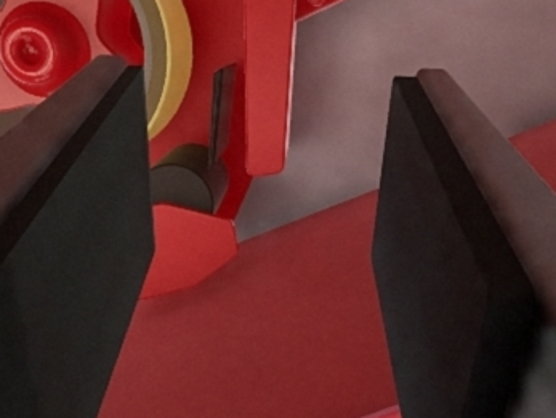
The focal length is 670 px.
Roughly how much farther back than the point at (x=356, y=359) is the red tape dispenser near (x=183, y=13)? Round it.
11 cm.
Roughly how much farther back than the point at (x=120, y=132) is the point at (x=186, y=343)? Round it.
13 cm.
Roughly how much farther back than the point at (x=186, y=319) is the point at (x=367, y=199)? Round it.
5 cm.
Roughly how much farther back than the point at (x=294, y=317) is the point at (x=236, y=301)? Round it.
3 cm.
